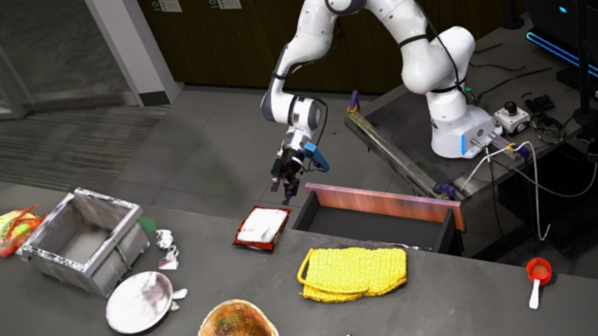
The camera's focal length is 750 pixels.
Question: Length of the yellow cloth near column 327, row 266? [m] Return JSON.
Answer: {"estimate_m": 0.31}

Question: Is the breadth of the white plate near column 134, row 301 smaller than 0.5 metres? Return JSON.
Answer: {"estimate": true}

